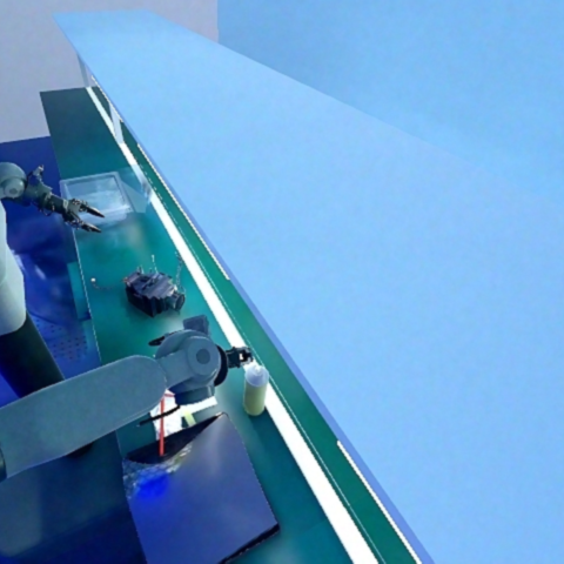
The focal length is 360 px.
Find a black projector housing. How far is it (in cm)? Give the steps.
Pixel: (140, 289)
Endpoints: (137, 308), (170, 276)
Apparent size = √((170 - 137)² + (308 - 276)²) = 46 px
True size ≈ 16.5 cm
Depth = focal length × true size / apparent size = 360 × 16.5 / 46 = 129.1 cm
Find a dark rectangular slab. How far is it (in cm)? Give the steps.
Pixel: (197, 479)
Endpoints: (135, 526), (256, 474)
Apparent size = √((256 - 135)² + (526 - 474)²) = 132 px
True size ≈ 29.9 cm
Depth = focal length × true size / apparent size = 360 × 29.9 / 132 = 81.5 cm
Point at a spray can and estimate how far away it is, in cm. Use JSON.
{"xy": [253, 389], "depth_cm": 94.2}
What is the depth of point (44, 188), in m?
1.088
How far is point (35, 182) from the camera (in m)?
1.058
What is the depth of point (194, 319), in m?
0.623
